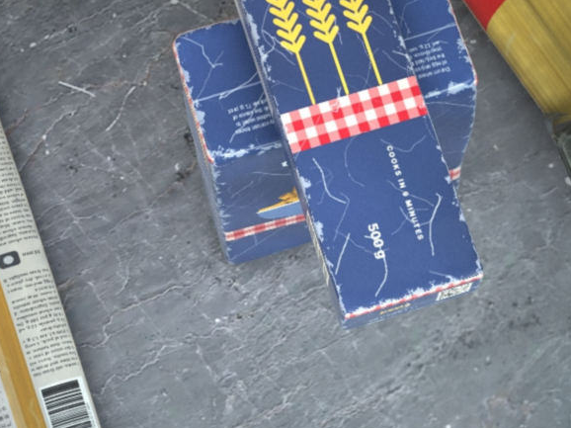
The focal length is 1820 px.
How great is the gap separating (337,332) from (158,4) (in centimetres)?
23.4

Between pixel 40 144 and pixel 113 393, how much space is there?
6.30 inches

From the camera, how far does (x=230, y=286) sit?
1.07 meters

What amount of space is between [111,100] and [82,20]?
56 mm

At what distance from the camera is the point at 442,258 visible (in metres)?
0.83

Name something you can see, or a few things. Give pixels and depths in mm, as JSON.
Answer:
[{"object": "narrow blue pasta box", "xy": [412, 232], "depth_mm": 839}]

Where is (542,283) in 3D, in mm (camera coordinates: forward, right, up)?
(1067, 151, -40)

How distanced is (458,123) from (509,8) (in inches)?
6.79

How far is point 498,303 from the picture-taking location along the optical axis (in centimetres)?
106.4

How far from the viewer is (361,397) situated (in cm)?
104.9

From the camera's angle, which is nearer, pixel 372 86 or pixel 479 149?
pixel 372 86

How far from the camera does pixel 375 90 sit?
2.814 feet

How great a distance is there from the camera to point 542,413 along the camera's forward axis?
1.04 meters

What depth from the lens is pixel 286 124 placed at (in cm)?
85.3

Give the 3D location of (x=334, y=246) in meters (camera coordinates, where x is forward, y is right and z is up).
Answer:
(0.836, 0.022, -0.015)

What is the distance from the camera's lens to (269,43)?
0.86 m

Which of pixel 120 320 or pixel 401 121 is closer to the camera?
pixel 401 121
